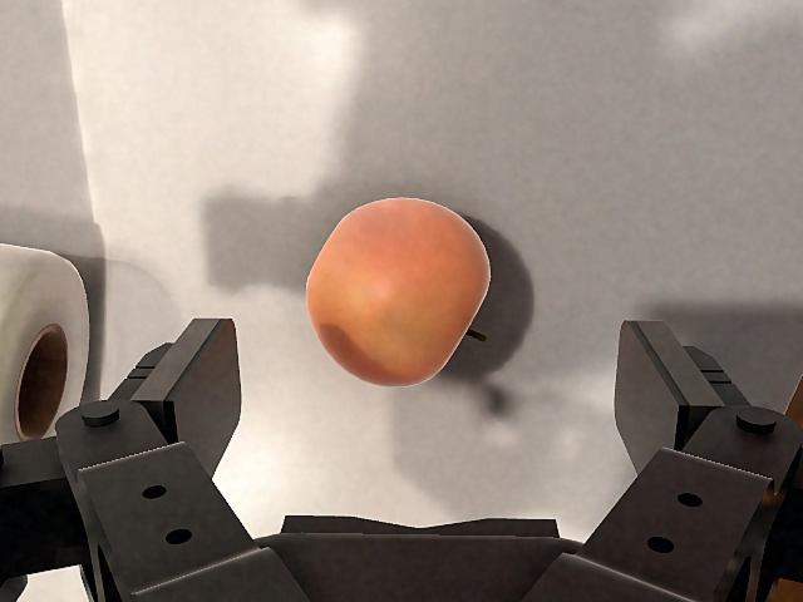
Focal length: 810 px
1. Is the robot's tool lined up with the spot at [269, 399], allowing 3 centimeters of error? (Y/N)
N
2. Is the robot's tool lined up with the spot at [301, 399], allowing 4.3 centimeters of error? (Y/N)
N
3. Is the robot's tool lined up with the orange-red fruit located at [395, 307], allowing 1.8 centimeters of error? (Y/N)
Y
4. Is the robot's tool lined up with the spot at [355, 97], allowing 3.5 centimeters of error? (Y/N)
N
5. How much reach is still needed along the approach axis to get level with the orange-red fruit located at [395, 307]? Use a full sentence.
The remaining forward travel before the fingers are even with the orange-red fruit located at [395, 307] is 2.4 centimeters.
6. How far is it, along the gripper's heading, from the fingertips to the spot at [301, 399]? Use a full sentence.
Along the gripper's pointing direction, the spot at [301, 399] lies ahead of the fingertips by 7.2 centimeters.
